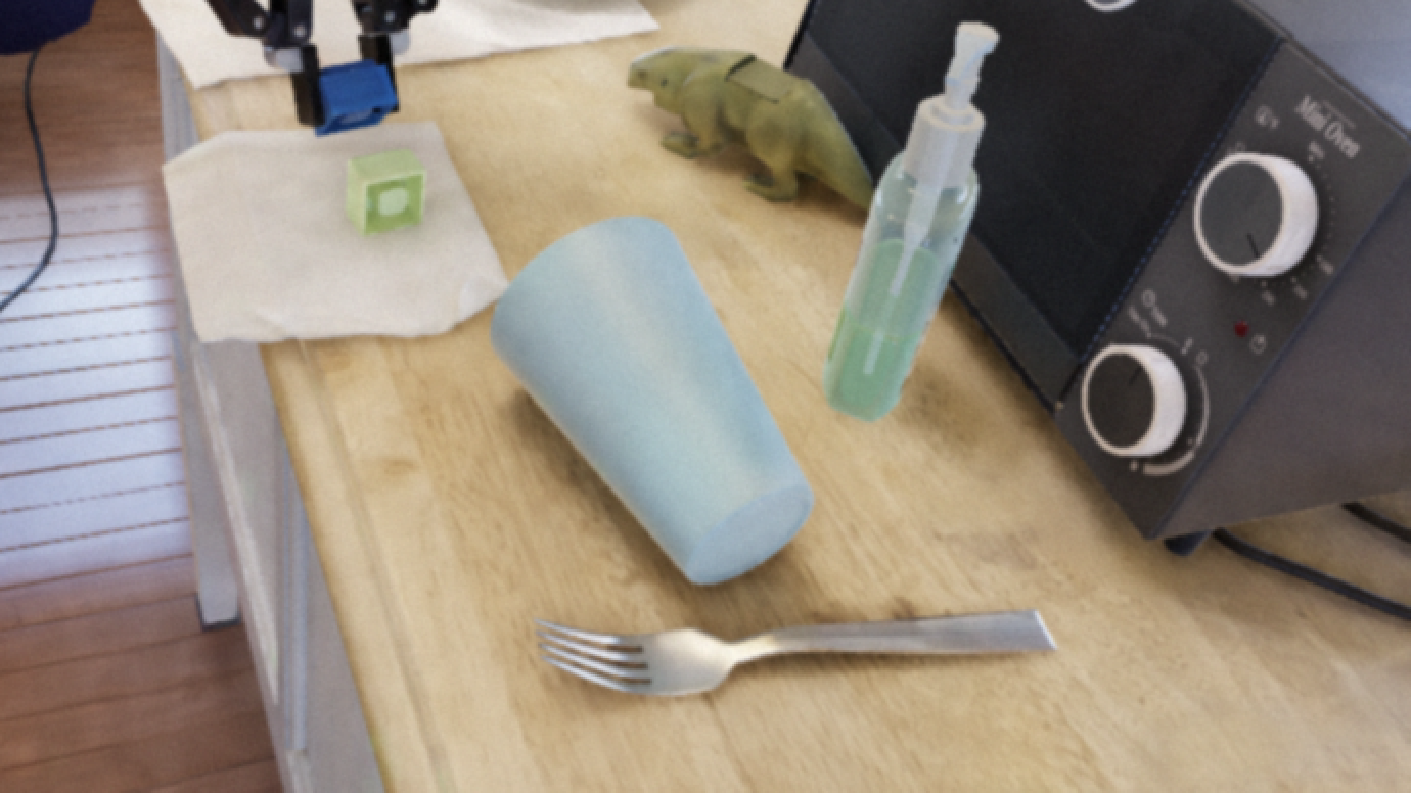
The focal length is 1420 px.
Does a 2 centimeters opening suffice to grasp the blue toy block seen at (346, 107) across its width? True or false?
false

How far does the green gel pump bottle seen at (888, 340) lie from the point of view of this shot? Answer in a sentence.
The distance from the camera to the green gel pump bottle seen at (888, 340) comes out to 58.9 centimeters.

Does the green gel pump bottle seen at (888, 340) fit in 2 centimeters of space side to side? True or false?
false

